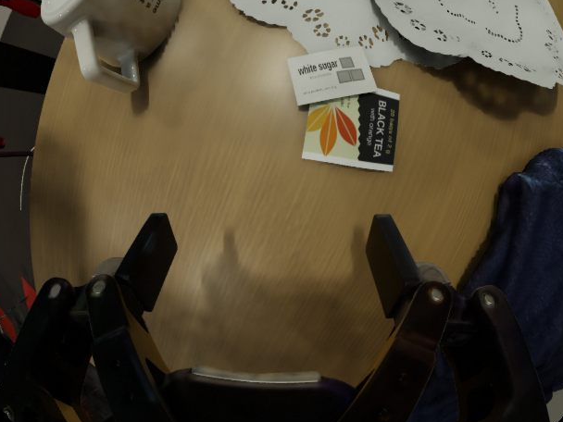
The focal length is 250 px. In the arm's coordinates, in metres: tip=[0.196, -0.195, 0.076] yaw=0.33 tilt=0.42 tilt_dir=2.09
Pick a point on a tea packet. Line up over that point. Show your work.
Tea packet: pixel (365, 137)
Going straight down, the gripper lands at: (282, 192)
Error right in the image ≈ 0.055 m
Error up in the image ≈ 0.038 m
Image right, in the arm's axes = (cos(yaw), sin(yaw)) = (cos(0.33), sin(0.33)) = (0.946, 0.324)
Image up, in the arm's axes = (-sin(yaw), cos(yaw)) = (-0.324, 0.946)
Move = error right × image right + error up × image up = 0.055 × (0.946, 0.324) + 0.038 × (-0.324, 0.946) = (0.040, 0.054) m
New position = tip + move = (0.196, -0.195) + (0.040, 0.054) = (0.236, -0.141) m
Length of the move = √(0.040² + 0.054²) = 0.067 m
Lined up already (within 0.02 m)? 0.067 ≥ 0.02, so no
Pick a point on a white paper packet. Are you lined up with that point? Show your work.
White paper packet: pixel (353, 68)
Going straight down, the gripper lands at: (282, 192)
Error right in the image ≈ 0.048 m
Error up in the image ≈ 0.086 m
Image right, in the arm's axes = (cos(yaw), sin(yaw)) = (cos(0.33), sin(0.33)) = (0.946, 0.324)
Image up, in the arm's axes = (-sin(yaw), cos(yaw)) = (-0.324, 0.946)
Move = error right × image right + error up × image up = 0.048 × (0.946, 0.324) + 0.086 × (-0.324, 0.946) = (0.018, 0.097) m
New position = tip + move = (0.196, -0.195) + (0.018, 0.097) = (0.214, -0.098) m
Length of the move = √(0.018² + 0.097²) = 0.099 m
Lined up (within 0.02 m)? 0.099 ≥ 0.02, so no
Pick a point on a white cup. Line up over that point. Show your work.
White cup: pixel (134, 11)
Going straight down, the gripper lands at: (282, 192)
Error right in the image ≈ -0.099 m
Error up in the image ≈ 0.129 m
Image right, in the arm's axes = (cos(yaw), sin(yaw)) = (cos(0.33), sin(0.33)) = (0.946, 0.324)
Image up, in the arm's axes = (-sin(yaw), cos(yaw)) = (-0.324, 0.946)
Move = error right × image right + error up × image up = -0.099 × (0.946, 0.324) + 0.129 × (-0.324, 0.946) = (-0.135, 0.090) m
New position = tip + move = (0.196, -0.195) + (-0.135, 0.090) = (0.061, -0.105) m
Length of the move = √((-0.135)² + 0.090²) = 0.162 m
Lined up already (within 0.02 m)? 0.162 ≥ 0.02, so no
